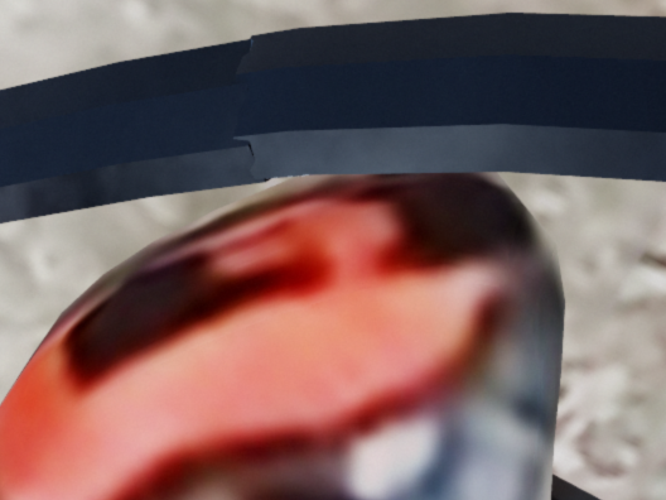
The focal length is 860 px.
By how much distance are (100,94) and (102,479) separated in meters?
0.040

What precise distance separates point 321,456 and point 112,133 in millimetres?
39

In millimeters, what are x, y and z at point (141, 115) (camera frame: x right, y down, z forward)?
(-18, -13, 82)

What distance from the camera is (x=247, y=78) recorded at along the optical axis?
8.0 centimetres

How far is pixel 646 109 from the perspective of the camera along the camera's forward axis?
7.1 centimetres

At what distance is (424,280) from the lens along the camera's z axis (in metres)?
0.085

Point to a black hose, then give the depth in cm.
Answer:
(170,120), 8.2 cm

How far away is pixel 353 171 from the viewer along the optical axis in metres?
0.081

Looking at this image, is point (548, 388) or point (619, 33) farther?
point (548, 388)

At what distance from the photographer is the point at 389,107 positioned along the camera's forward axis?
0.249 ft

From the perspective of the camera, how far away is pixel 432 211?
90 mm

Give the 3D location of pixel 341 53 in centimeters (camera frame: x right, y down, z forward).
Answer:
(0.1, -1.8, 7.8)

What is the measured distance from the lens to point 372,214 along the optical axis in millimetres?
90

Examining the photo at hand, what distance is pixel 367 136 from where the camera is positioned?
0.077 m

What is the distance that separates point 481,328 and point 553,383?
0.046 feet

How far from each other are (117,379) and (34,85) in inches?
1.24

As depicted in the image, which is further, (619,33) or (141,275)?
(141,275)
